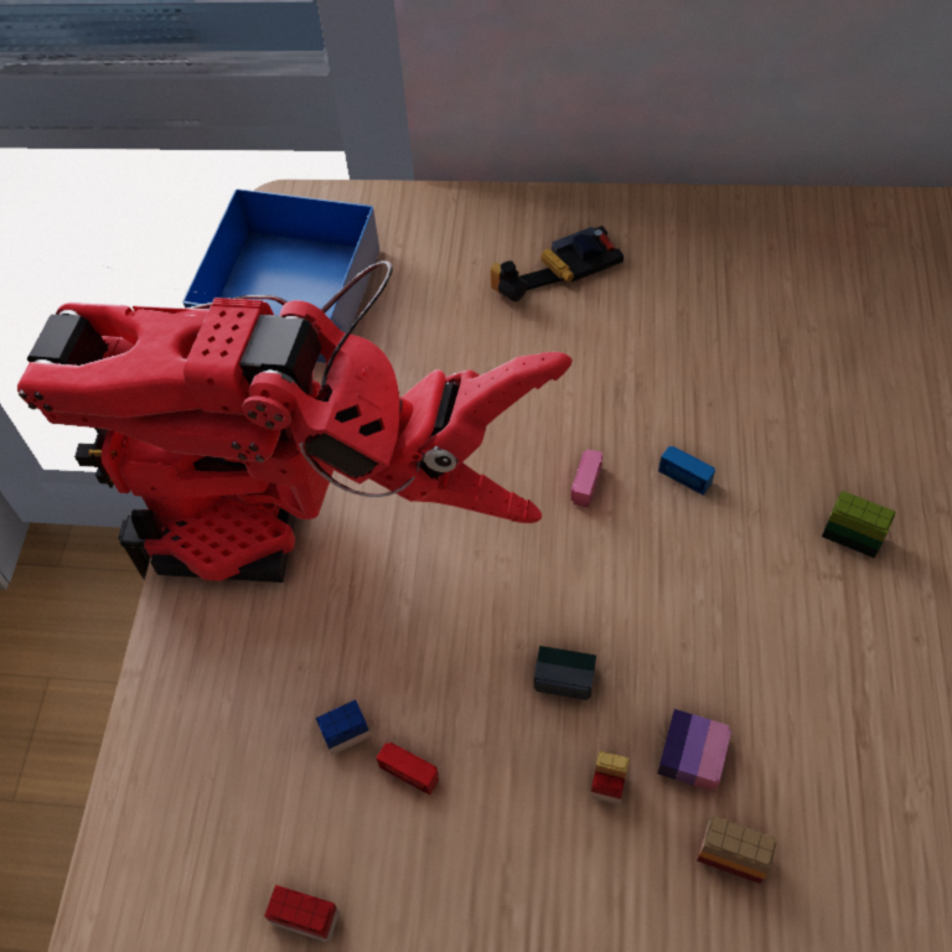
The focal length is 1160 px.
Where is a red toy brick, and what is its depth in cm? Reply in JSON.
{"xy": [410, 769], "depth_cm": 60.9}
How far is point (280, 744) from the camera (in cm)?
64.0
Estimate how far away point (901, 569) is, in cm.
66.2
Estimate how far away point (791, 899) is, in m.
0.57
